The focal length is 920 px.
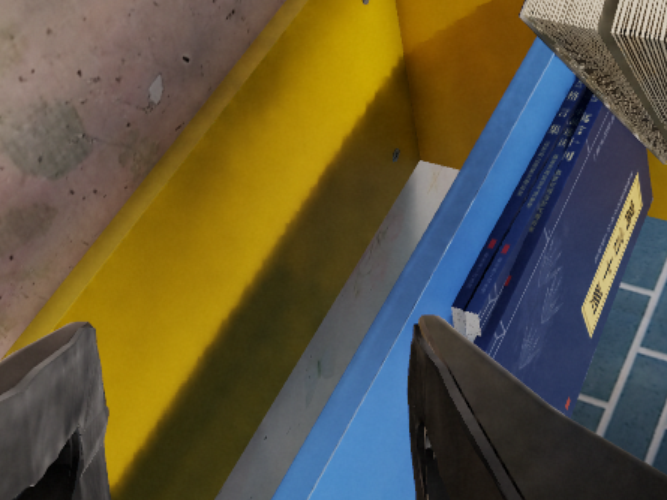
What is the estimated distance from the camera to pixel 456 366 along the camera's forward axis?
3.53 inches

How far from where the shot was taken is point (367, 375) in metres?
0.326

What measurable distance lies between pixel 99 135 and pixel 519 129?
0.580 feet

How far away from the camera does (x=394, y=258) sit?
27.77 inches

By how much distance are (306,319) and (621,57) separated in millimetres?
437

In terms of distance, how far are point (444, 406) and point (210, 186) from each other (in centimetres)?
36.7

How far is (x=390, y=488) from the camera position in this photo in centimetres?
37.4

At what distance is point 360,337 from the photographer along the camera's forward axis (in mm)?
686

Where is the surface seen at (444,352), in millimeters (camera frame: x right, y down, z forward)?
(11, 11, 95)

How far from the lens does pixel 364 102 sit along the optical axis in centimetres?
56.2

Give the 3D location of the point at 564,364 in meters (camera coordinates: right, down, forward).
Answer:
(0.117, 0.058, 0.465)

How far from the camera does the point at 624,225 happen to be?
19.99 inches

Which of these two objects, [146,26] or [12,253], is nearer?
[12,253]

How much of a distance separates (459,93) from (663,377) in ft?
1.049

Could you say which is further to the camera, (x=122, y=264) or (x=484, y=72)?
(x=484, y=72)

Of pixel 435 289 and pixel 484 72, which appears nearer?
pixel 435 289

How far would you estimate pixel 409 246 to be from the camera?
727mm

